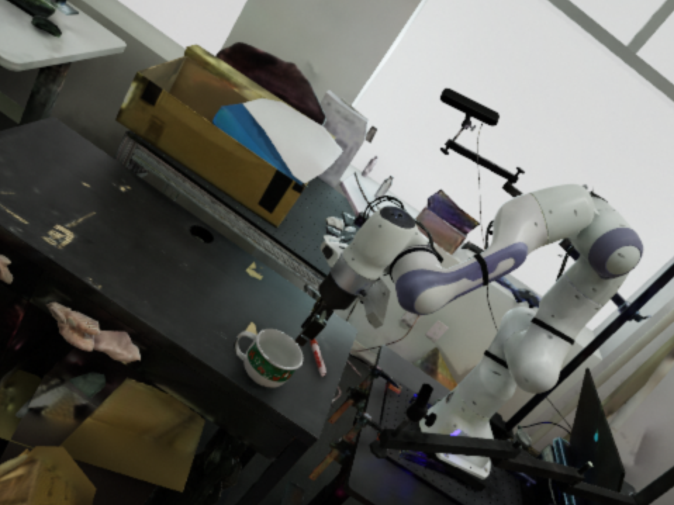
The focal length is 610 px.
Wider than 0.2 ft? I mean the white green mug. (Y/N) Y.
What's the range from the camera to the white sheet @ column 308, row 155? Approximately 6.0 ft.
Tell me how far into the scene the white green mug sits, measured from the camera. Approximately 4.7 ft.
How far is the carton @ column 173, row 104 from where the picture was taken? Approximately 5.4 ft.
